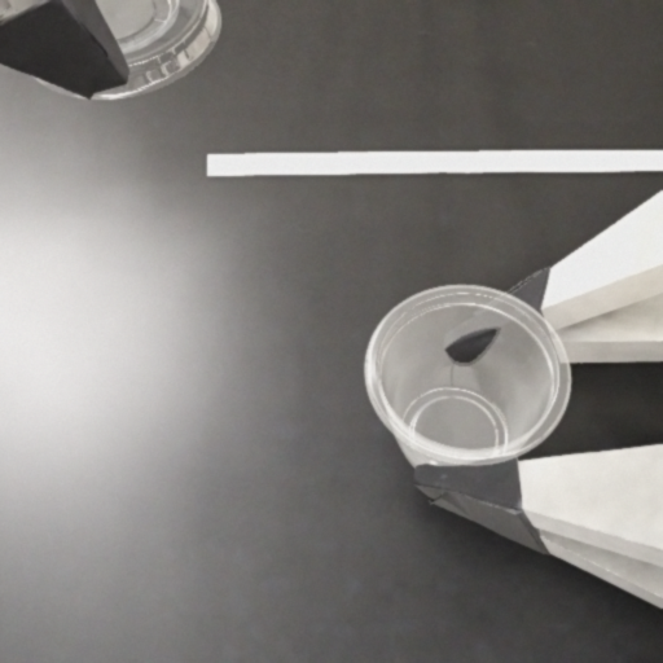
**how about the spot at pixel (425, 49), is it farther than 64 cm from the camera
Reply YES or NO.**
NO

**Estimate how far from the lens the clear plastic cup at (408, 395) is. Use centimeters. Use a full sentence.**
The camera is separated from the clear plastic cup at (408, 395) by 20.3 cm.

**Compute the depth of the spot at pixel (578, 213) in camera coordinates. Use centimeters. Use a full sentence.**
The spot at pixel (578, 213) lies at roughly 23.8 cm from the camera.

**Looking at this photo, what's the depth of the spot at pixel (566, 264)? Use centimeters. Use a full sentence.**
Along the camera's viewing axis, the spot at pixel (566, 264) is 18.2 cm out.

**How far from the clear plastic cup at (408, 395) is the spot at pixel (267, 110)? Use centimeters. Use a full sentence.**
Measured point to point, the spot at pixel (267, 110) and the clear plastic cup at (408, 395) are 11.8 cm apart.

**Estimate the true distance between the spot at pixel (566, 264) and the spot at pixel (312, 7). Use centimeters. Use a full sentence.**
Measured in 3D, the distance from the spot at pixel (566, 264) to the spot at pixel (312, 7) is 16.5 cm.

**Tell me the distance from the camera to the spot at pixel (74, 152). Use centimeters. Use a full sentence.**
The camera is separated from the spot at pixel (74, 152) by 26.3 cm.

